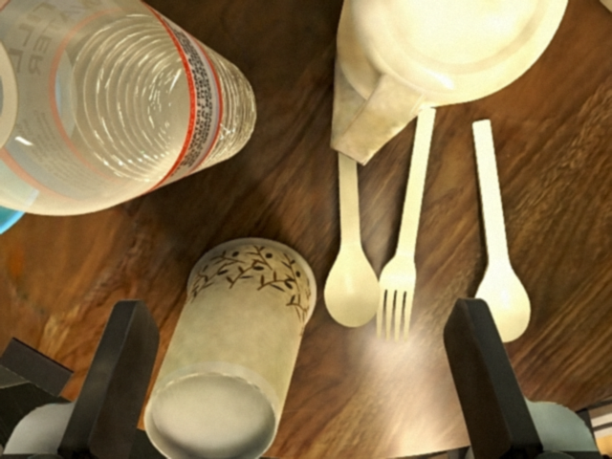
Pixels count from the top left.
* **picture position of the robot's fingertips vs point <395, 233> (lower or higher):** lower
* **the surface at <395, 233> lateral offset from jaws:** 6 centimeters right
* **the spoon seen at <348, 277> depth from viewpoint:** 27 centimeters
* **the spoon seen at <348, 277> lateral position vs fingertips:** 3 centimeters right
